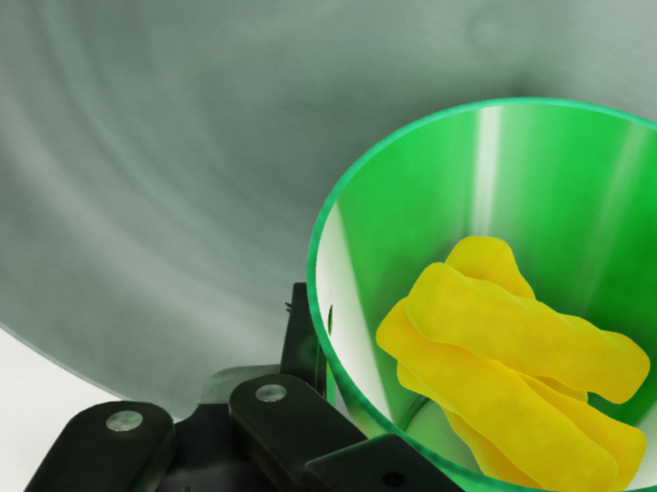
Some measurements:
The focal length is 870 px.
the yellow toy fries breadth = 0.014 m
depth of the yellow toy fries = 0.168 m
